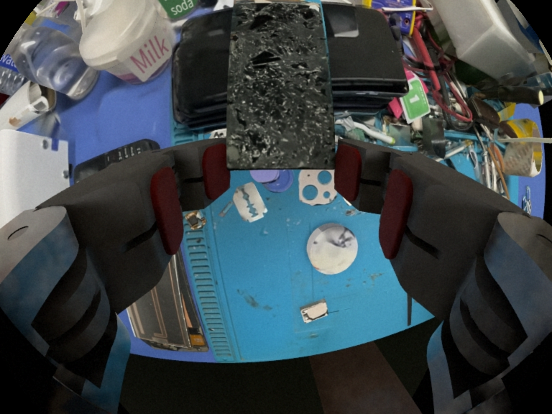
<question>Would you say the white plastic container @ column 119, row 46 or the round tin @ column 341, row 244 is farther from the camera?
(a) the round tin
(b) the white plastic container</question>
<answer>(a) the round tin</answer>
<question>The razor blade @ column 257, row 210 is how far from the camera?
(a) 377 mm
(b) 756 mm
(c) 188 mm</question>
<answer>(c) 188 mm</answer>
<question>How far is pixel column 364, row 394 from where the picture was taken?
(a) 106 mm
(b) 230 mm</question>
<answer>(b) 230 mm</answer>
